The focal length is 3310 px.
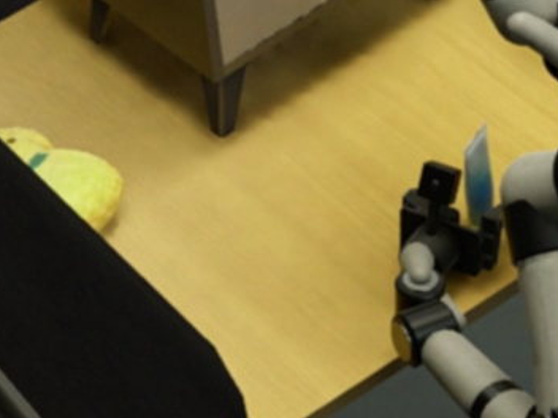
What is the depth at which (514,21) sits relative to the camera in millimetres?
3594

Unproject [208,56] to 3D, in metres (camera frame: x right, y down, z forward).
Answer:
(-0.083, -0.181, 3.912)

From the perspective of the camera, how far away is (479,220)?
3884 millimetres

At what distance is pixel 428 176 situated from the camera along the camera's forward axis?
374.1 centimetres

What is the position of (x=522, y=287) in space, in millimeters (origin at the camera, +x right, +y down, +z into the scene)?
(253, 82, 3447)

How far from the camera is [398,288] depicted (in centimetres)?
370.3

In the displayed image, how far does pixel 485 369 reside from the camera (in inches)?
140.54

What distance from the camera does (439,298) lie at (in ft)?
12.139

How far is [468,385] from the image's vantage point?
11.686 ft

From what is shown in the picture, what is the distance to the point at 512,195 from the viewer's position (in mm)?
3450

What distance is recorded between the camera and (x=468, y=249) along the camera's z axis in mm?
3784
